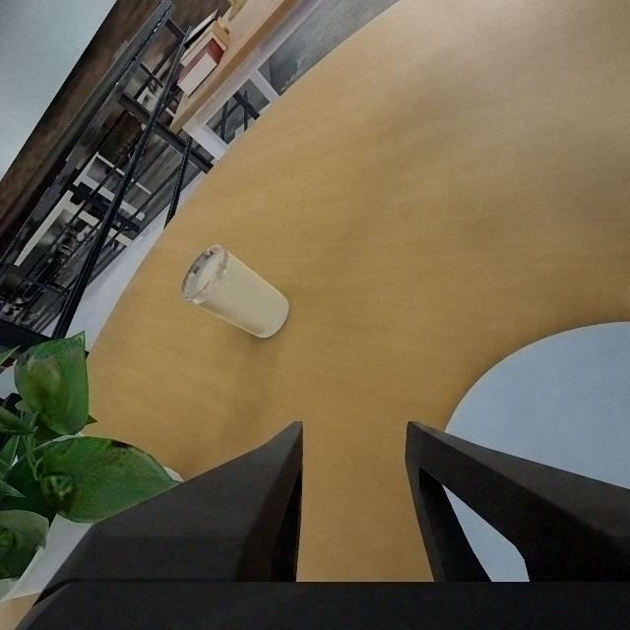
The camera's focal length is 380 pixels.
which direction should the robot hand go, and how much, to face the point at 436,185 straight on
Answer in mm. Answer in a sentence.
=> The planar move that aligns the end effector with the point at 436,185 is 87 millimetres right and 91 millimetres up.
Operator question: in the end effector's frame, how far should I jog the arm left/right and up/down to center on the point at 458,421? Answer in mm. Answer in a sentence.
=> In the tool frame, pointing the fingers straight at the point at 458,421 calls for a shift of 61 millimetres right and 35 millimetres down.
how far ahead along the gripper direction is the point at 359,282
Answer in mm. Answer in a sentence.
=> Ignoring sideways offset, the point at 359,282 is ahead of the fingertips along the tool axis by 208 millimetres.
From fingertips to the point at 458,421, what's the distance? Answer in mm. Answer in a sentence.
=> Measured at the fingertips, my distance to the point at 458,421 is 99 millimetres.
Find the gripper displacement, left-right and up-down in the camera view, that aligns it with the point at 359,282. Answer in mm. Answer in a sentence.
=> The gripper is lined up with the point at 359,282 once it moves 25 millimetres right and 13 millimetres up.
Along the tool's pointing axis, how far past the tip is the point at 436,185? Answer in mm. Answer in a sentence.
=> Projected onto the approach axis, the distance from the fingertips to the point at 436,185 comes to 222 millimetres.
